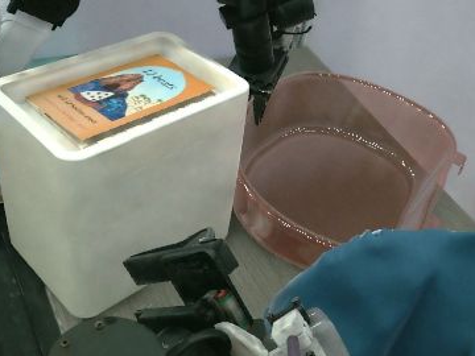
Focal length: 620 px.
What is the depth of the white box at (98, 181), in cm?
81.8
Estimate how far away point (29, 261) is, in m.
0.863
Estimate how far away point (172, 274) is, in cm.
41.6
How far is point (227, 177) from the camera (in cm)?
86.9
